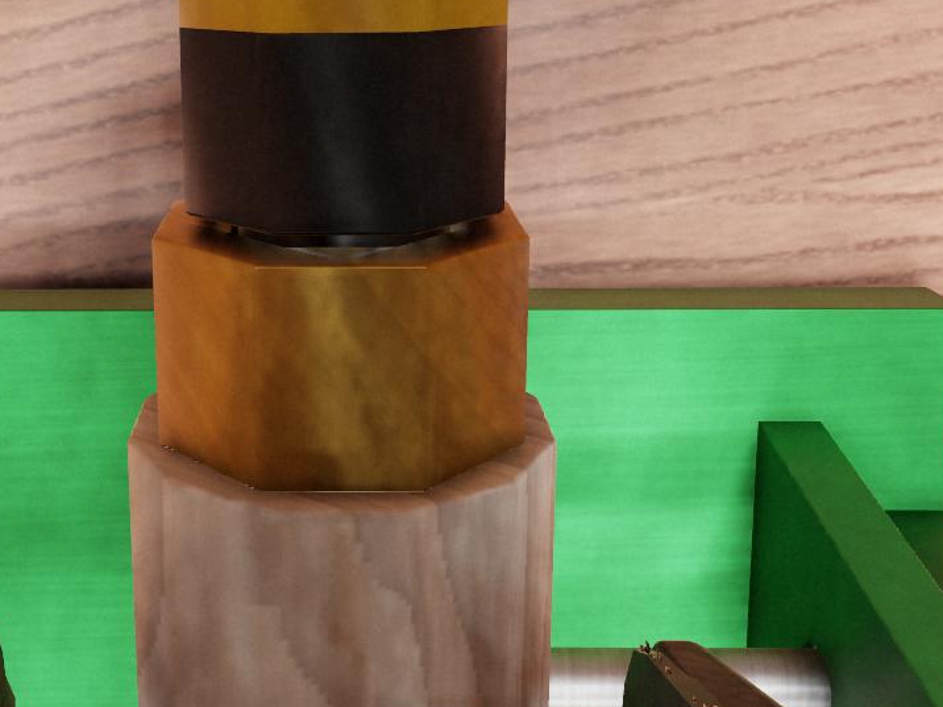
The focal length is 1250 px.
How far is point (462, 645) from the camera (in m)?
0.075
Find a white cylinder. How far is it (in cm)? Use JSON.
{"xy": [275, 549], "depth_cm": 7.2}
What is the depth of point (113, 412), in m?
0.242
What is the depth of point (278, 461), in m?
0.073
